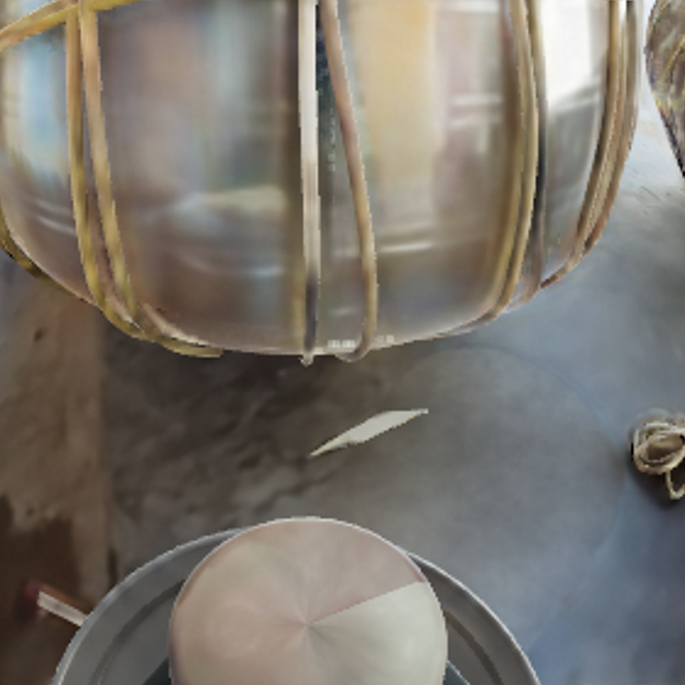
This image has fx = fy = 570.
(1) The surface at (184,289) or the surface at (238,67), which one's closer?
Solution: The closer one is the surface at (238,67).
(2) Is the surface at (456,50) out past 400 millimetres from the camera?
Solution: No
(3) Estimate depth: the surface at (294,211). (in millimetres)
Solution: The surface at (294,211) sits about 165 millimetres away.
(4) How far would I have to move to get from the surface at (265,287) to the surface at (456,50) in a straight line (millimetres)?
Solution: My estimate is 94 millimetres.
(5) Distance of the surface at (69,84) from the lens (millimetres)?
Solution: About 142 millimetres from the camera.
(6) What's the depth to the surface at (265,287) (millimetres)?
Solution: 183 millimetres, roughly.
